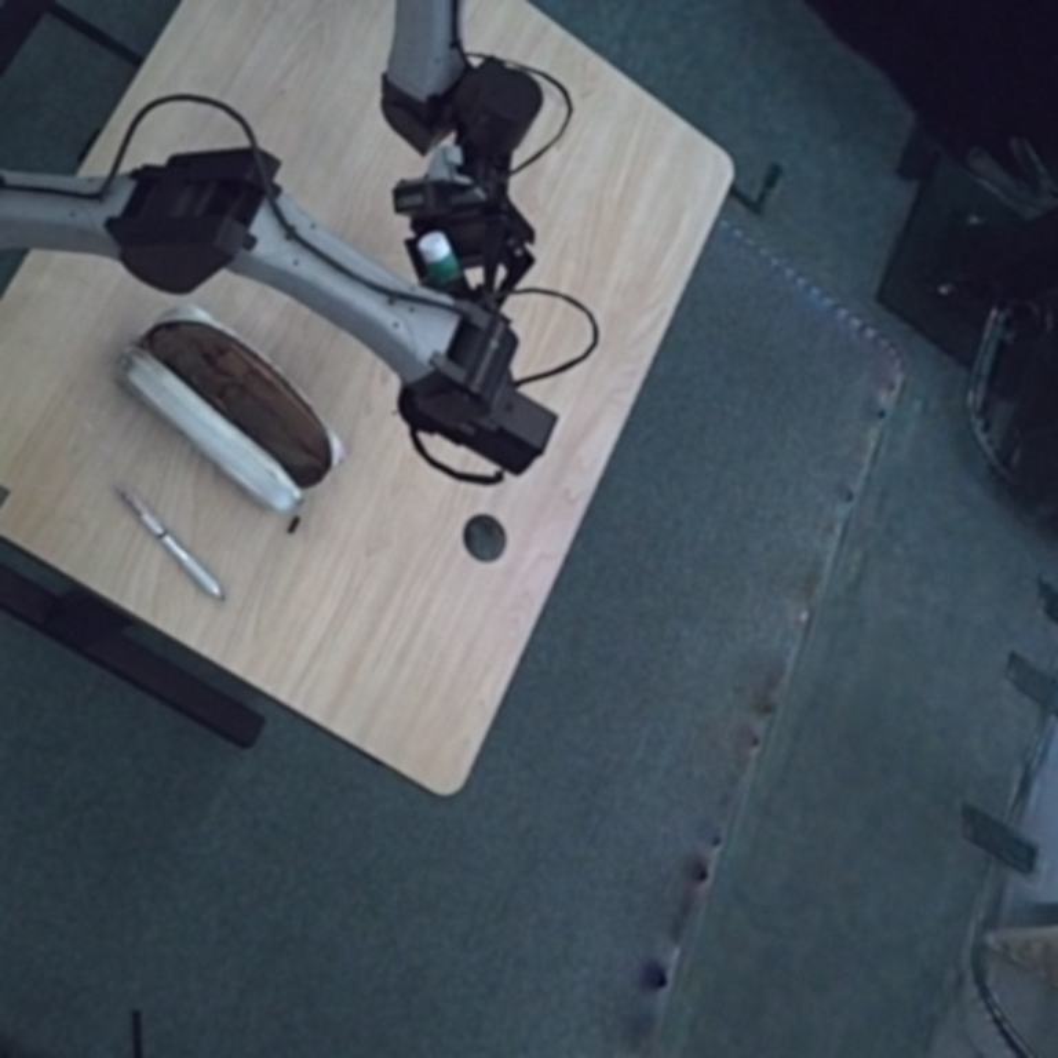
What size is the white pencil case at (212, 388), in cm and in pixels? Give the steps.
Physical span ≈ 21.2 cm
Opposite edges: (143, 330), (322, 480)
Span in pixels = √((322 - 143)² + (480 - 330)²) = 234 px
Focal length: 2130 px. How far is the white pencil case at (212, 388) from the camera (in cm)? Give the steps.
Depth = focal length · physical span / span in pixels = 2130 · 21.2 / 234 = 193.0 cm
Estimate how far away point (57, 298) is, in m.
1.94
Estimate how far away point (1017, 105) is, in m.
3.25
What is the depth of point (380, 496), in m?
2.06
